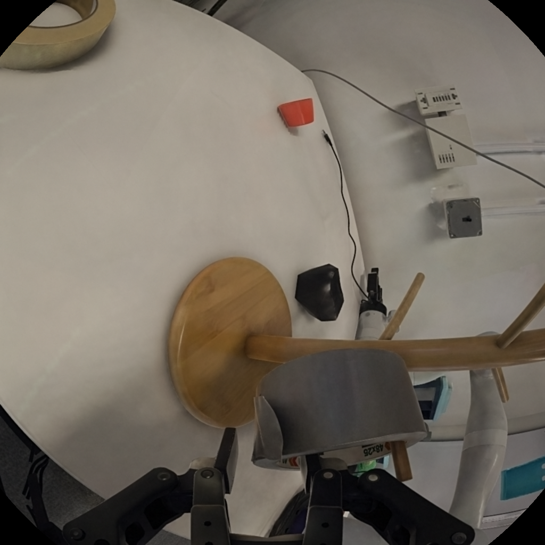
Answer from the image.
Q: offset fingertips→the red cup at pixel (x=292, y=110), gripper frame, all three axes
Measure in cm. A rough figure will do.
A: Right by 3 cm; up by 35 cm; forward by 19 cm
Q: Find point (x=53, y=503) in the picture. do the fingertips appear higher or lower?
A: Higher
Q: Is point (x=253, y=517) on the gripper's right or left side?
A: Left
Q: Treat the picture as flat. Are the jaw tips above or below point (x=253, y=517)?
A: Above
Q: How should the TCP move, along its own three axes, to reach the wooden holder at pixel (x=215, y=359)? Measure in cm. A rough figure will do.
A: Left by 4 cm; up by 3 cm; forward by 6 cm
